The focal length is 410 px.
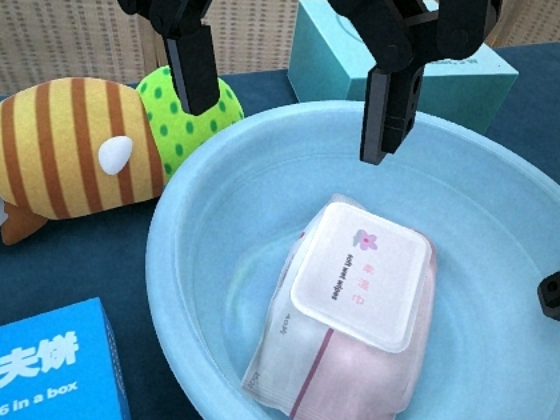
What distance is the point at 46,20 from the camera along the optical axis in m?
0.90

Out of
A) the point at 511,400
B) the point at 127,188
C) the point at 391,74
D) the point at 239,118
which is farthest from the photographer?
the point at 239,118

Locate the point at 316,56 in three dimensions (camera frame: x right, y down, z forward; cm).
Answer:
(3.6, -15.1, 40.4)

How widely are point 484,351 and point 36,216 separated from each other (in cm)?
32.4

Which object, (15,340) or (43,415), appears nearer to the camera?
(43,415)

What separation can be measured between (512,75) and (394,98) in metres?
0.30

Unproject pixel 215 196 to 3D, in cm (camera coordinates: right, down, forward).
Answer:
(-4.1, -0.9, 25.9)

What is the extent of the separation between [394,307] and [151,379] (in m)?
0.15

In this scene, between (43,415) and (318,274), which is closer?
(43,415)

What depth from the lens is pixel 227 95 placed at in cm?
32.7

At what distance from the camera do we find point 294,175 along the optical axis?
0.31 m

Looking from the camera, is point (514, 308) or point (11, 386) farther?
point (514, 308)

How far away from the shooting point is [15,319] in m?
0.26

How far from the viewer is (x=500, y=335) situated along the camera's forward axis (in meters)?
0.27

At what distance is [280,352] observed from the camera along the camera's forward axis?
230 mm

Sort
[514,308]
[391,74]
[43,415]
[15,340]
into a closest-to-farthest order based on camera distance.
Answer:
[391,74] < [43,415] < [15,340] < [514,308]

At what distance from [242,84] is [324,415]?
0.37m

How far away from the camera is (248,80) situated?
48.9 centimetres

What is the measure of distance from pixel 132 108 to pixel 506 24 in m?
1.23

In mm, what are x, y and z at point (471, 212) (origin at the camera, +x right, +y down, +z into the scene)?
(136, 2, 297)

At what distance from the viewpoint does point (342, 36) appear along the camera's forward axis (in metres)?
0.39

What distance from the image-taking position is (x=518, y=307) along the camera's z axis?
263mm

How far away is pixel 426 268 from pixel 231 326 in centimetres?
13.1
